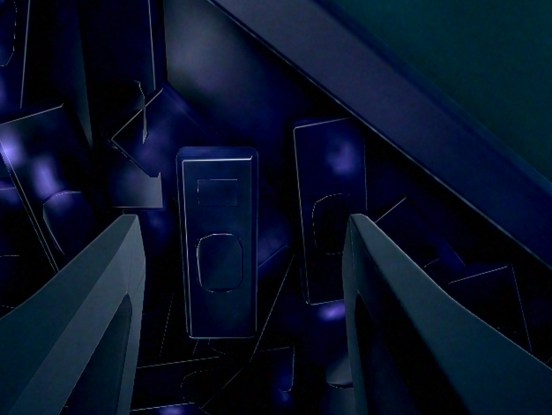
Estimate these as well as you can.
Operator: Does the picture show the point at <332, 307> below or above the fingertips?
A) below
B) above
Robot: A
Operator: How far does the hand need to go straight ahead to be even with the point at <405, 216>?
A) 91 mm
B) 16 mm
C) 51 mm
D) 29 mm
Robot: B
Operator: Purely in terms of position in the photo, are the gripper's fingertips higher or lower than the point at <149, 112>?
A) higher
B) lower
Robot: B
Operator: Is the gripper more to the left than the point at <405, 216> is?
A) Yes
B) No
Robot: A
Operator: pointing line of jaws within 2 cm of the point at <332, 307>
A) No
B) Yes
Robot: A
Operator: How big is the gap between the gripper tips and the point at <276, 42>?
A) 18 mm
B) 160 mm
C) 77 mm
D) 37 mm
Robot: D
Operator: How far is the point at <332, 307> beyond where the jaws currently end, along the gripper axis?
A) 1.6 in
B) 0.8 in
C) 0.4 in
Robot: C
